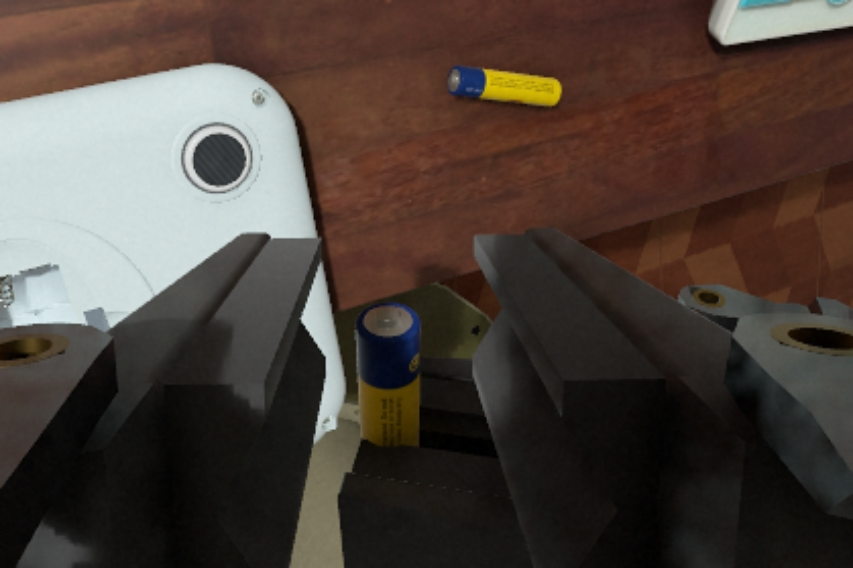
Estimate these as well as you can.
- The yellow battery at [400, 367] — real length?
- 2.5 cm
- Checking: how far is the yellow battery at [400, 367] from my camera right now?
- 11.3 cm
